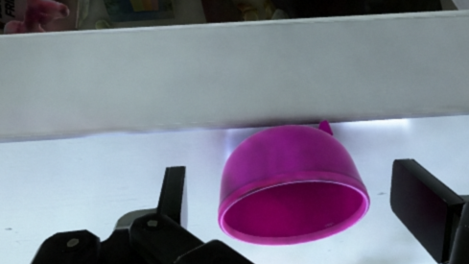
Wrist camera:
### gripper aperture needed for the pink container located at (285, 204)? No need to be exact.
About 0.05 m

